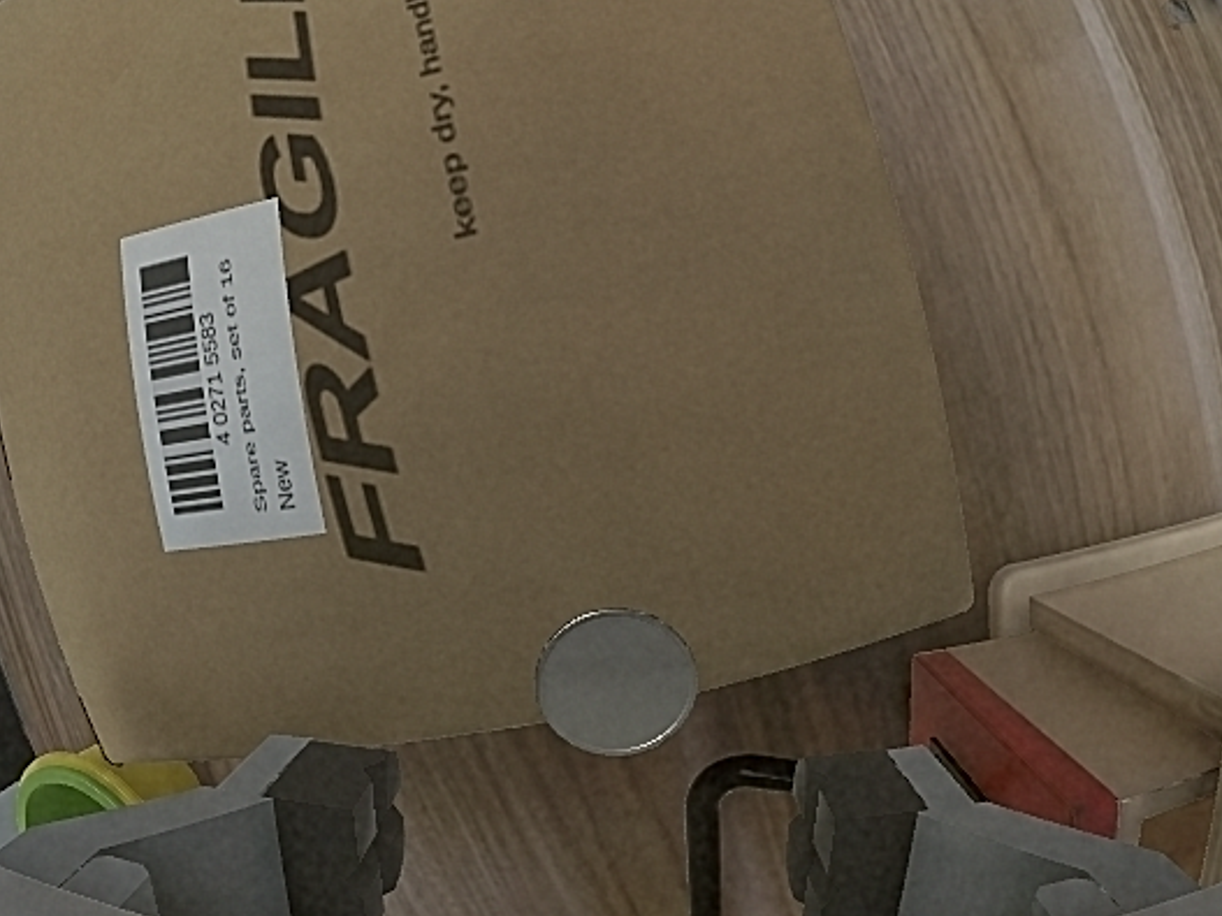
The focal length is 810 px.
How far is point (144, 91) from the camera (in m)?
0.117
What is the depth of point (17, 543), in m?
0.208
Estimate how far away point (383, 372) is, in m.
0.114
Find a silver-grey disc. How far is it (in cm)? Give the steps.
Position in the image: (592, 687)
Edges: (535, 681), (697, 681)
Span in pixels = 697 − 535 = 162 px
Real span ≈ 2.4 cm
Distance = focal length × real span ÷ span in pixels = 810 × 2.4 ÷ 162 = 12.0 cm
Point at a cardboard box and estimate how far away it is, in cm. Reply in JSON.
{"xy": [256, 404], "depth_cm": 11.4}
